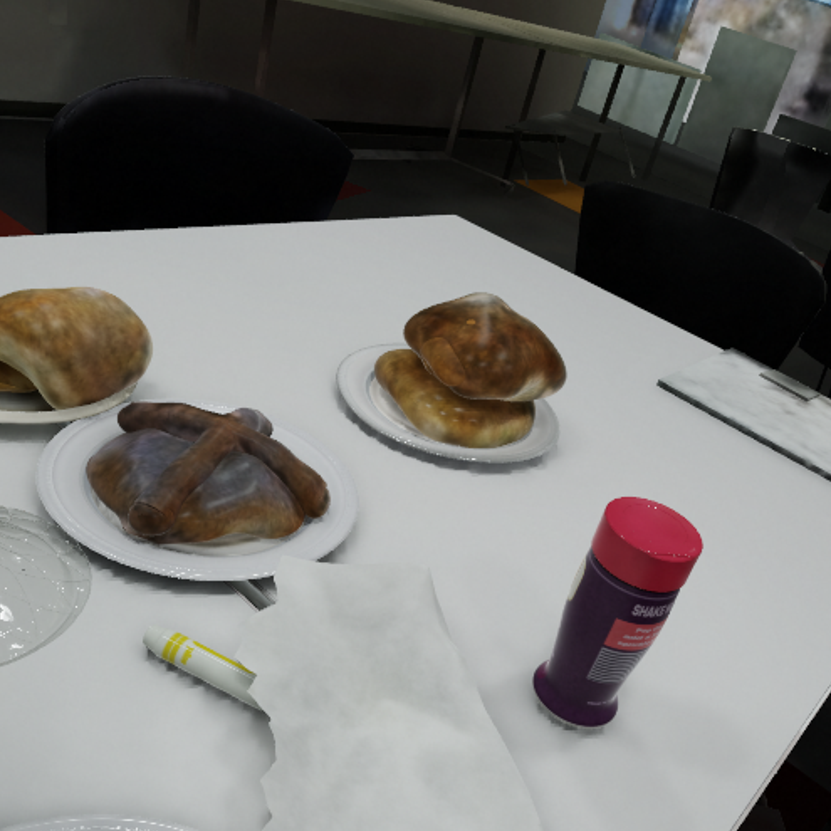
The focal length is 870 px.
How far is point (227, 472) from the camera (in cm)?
50.8
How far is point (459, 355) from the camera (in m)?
0.643
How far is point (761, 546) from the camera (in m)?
0.676
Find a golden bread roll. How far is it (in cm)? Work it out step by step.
Location: (59, 355)
Edges: (30, 379), (100, 288)
Span in pixels = √((100 - 30)² + (379 - 288)²) = 115 px
True span ≈ 7.6 cm
Depth = focal length × true span / span in pixels = 870 × 7.6 / 115 = 57.5 cm
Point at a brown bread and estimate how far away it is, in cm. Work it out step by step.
Location: (207, 455)
Edges: (85, 473), (316, 473)
Span in pixels = 316 - 85 = 231 px
True span ≈ 13.3 cm
Depth = focal length × true span / span in pixels = 870 × 13.3 / 231 = 50.1 cm
